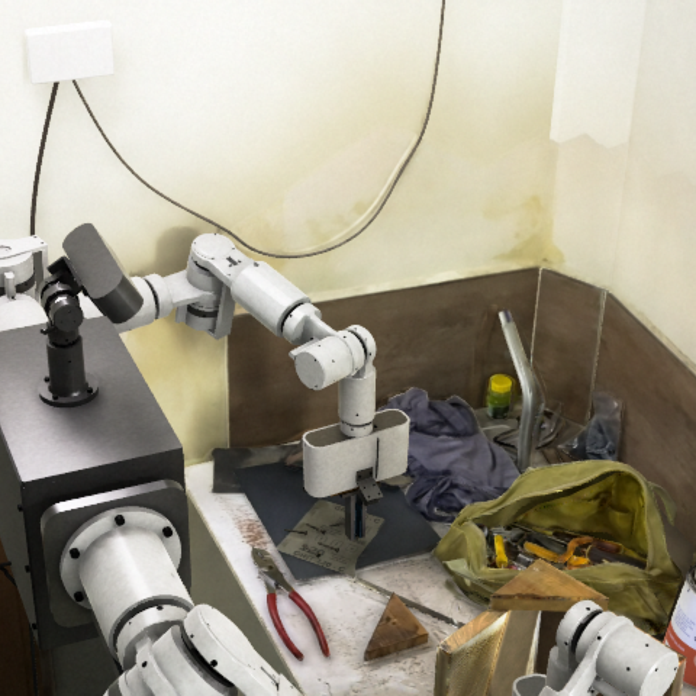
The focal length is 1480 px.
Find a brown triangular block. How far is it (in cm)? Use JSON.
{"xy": [386, 634], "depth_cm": 204.7}
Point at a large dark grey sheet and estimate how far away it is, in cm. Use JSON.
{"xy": [266, 483], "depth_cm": 238.2}
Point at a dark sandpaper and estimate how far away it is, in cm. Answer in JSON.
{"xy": [251, 458], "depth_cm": 244.5}
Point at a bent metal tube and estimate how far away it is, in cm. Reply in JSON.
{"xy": [519, 351], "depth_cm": 236.2}
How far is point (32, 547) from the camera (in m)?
1.560
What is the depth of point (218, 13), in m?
2.104
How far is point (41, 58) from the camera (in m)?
2.048
